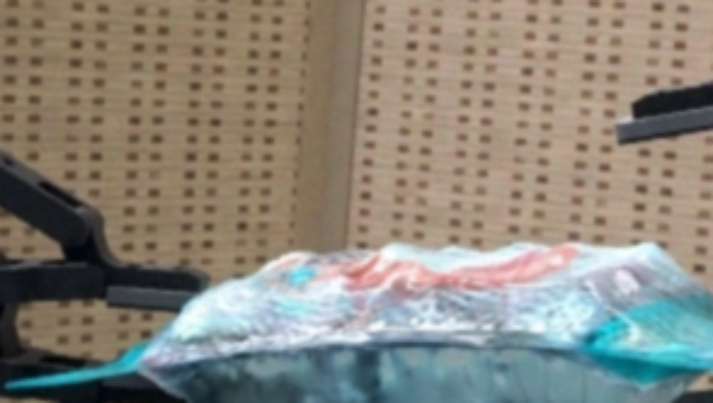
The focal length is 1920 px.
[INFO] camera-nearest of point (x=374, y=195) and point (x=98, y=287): point (x=98, y=287)
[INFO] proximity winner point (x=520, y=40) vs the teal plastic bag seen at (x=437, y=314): the teal plastic bag seen at (x=437, y=314)
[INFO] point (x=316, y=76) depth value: 1.8 metres
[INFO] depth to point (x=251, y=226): 1.8 metres
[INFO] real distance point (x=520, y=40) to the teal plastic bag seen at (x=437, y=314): 1.2 metres
